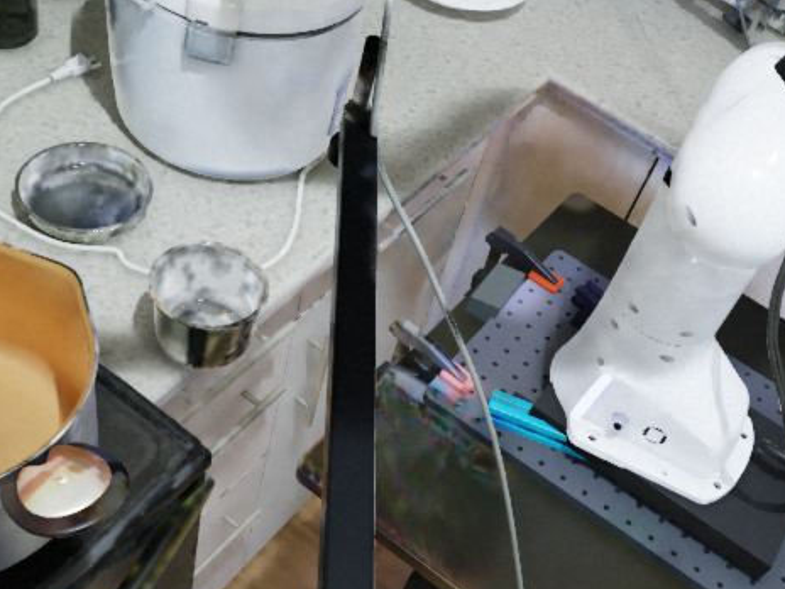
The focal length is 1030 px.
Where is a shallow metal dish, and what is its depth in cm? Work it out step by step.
Position in the image: (68, 183)
Edges: (15, 192), (153, 192)
Span in the image = 153 - 15 = 138 px
Physical span ≈ 13.2 cm
Depth = focal length · physical span / span in the image = 1030 · 13.2 / 138 = 98.5 cm
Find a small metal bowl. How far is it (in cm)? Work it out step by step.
Position in the image: (207, 322)
Edges: (208, 240), (208, 368)
Span in the image = 368 - 240 = 128 px
Physical span ≈ 12.0 cm
Depth = focal length · physical span / span in the image = 1030 · 12.0 / 128 = 96.6 cm
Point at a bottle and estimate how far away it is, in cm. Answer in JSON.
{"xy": [10, 7], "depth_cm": 115.3}
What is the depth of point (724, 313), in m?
0.938
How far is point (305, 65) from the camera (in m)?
1.038
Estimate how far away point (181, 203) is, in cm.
110.2
